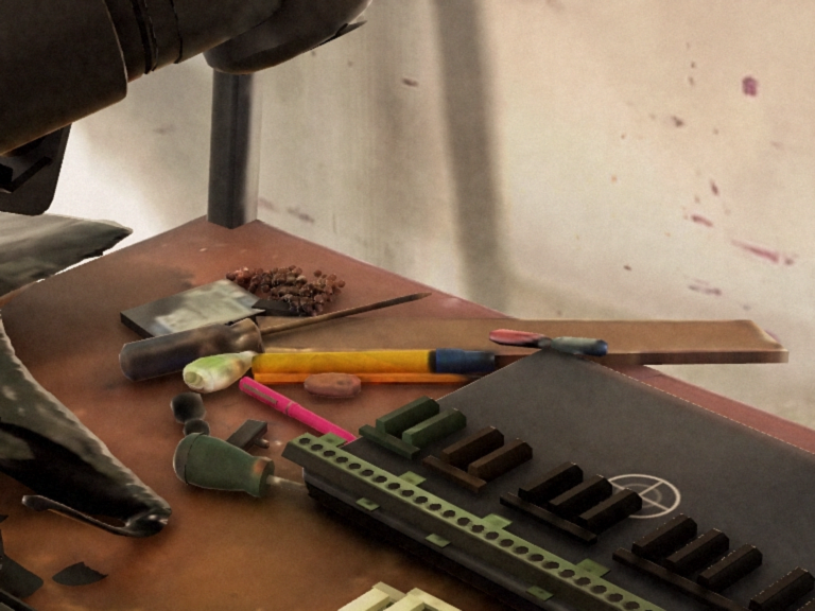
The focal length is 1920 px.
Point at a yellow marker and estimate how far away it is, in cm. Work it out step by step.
Location: (377, 361)
Opposite edges: (251, 361), (437, 360)
Size in pixels = √((437 − 251)² + (361 − 360)²) = 186 px
True size ≈ 13.0 cm
Distance from the camera = focal length × true size ÷ size in pixels = 1920 × 13.0 ÷ 186 = 134.2 cm
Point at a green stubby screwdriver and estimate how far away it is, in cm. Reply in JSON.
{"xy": [192, 465], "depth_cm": 120.4}
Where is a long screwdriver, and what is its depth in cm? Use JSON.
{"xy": [191, 347], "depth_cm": 135.4}
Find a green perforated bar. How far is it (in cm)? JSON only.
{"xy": [471, 533], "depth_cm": 111.1}
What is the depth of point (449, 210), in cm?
164.2
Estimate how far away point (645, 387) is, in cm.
129.0
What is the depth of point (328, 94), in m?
1.690
